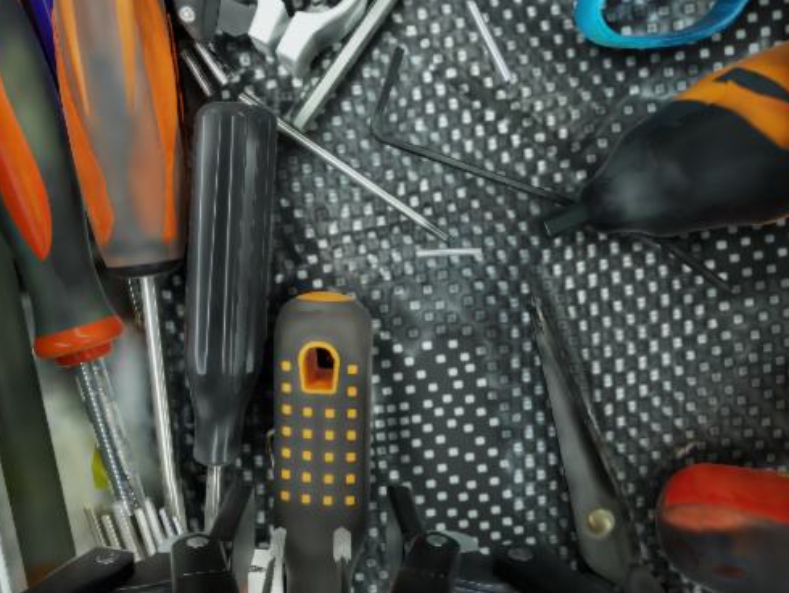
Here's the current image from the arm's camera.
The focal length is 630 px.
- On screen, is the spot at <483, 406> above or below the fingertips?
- Above.
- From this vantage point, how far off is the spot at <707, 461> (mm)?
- ~204 millimetres.
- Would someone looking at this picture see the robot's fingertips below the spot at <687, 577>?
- No.
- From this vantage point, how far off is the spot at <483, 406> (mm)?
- ~203 millimetres.
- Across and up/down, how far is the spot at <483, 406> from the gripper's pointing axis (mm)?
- Right by 52 millimetres, up by 29 millimetres.
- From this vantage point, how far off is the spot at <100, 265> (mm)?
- ~203 millimetres.
